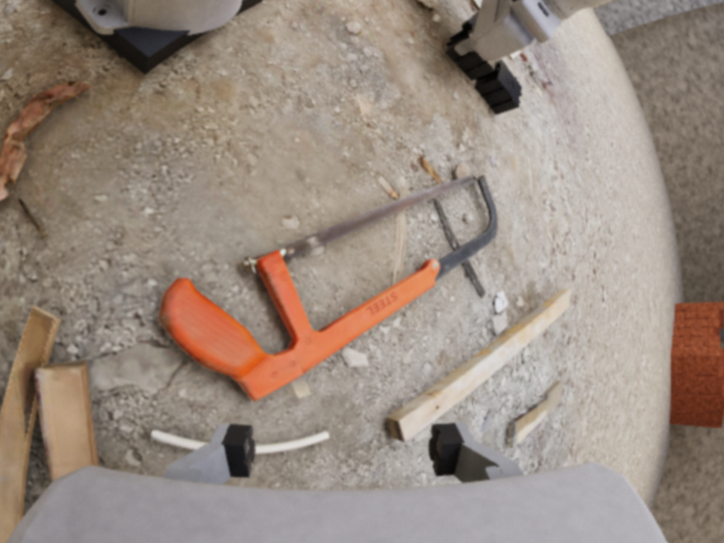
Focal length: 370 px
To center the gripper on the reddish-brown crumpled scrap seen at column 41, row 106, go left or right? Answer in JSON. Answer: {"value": "left"}
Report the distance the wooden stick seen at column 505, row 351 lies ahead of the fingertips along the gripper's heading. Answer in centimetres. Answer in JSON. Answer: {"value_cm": 28.9}
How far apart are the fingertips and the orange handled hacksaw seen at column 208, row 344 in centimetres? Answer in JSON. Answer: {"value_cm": 14.3}
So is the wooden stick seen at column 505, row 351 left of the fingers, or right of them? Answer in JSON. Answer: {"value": "right"}
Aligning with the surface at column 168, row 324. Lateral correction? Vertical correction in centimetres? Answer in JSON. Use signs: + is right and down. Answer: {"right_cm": -12.0, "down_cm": -1.6}
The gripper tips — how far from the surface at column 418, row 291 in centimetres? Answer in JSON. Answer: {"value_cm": 24.7}
